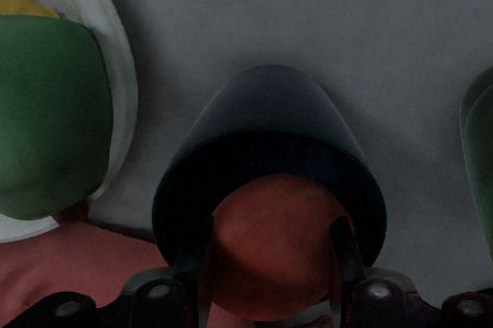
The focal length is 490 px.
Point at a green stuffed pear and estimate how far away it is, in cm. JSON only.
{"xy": [15, 138], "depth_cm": 15.1}
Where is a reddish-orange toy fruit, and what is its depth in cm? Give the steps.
Location: (262, 257)
Endpoints: (281, 172), (284, 318)
Size in the image = √((284 − 281)² + (318 − 172)²) = 146 px
True size ≈ 4.4 cm
Distance = focal length × true size ÷ size in the image = 490 × 4.4 ÷ 146 = 14.8 cm
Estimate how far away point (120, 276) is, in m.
0.245
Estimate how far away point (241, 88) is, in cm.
18.1
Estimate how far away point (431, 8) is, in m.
0.205
